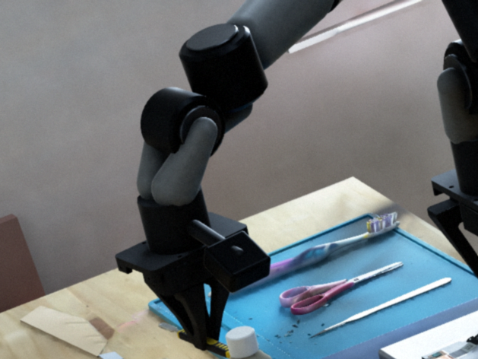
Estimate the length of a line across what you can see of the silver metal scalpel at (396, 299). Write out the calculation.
Actual size ~ 13.3 cm
Edge pixels: (320, 331), (451, 278)
Size in the image = sqrt((451 - 320)**2 + (331 - 278)**2) = 141 px
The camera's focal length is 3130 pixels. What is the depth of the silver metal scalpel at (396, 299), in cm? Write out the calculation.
Depth = focal length * actual size / size in the image = 3130 * 13.3 / 141 = 295.2 cm
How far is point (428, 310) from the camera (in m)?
2.77
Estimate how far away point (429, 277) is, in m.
2.84
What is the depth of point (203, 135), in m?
2.63
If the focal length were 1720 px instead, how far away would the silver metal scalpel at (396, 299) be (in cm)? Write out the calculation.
Depth = focal length * actual size / size in the image = 1720 * 13.3 / 141 = 162.2 cm
